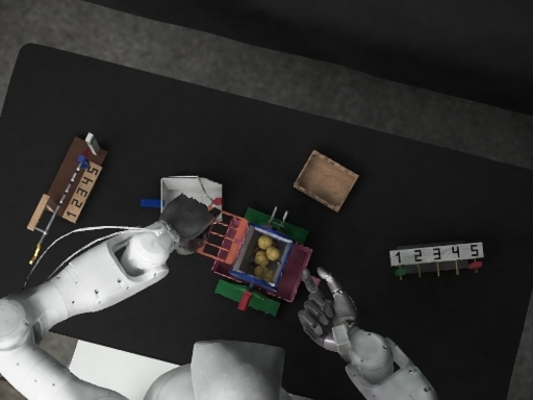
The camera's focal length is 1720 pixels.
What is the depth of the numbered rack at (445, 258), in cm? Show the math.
Actual size ≈ 19.8 cm
Opposite edges: (390, 263), (483, 255)
Size in the image = √((483 - 390)² + (263 - 255)²) = 93 px
Distance = focal length × actual size / size in the image = 1720 × 19.8 / 93 = 366.2 cm
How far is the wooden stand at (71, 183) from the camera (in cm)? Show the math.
Actual size ≈ 29.0 cm
Opposite edges: (32, 263), (94, 138)
Size in the image = √((94 - 32)² + (263 - 138)²) = 140 px
Distance = focal length × actual size / size in the image = 1720 × 29.0 / 140 = 356.3 cm
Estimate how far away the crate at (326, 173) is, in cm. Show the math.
Actual size ≈ 11.3 cm
Opposite edges: (303, 167), (348, 194)
Size in the image = √((348 - 303)² + (194 - 167)²) = 52 px
Distance = focal length × actual size / size in the image = 1720 × 11.3 / 52 = 373.8 cm
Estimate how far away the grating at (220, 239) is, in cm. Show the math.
Actual size ≈ 9.8 cm
Opposite edges: (214, 258), (230, 213)
Size in the image = √((230 - 214)² + (258 - 213)²) = 48 px
Distance = focal length × actual size / size in the image = 1720 × 9.8 / 48 = 351.2 cm
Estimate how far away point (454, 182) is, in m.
3.739
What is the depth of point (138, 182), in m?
3.726
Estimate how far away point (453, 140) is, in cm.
453.2
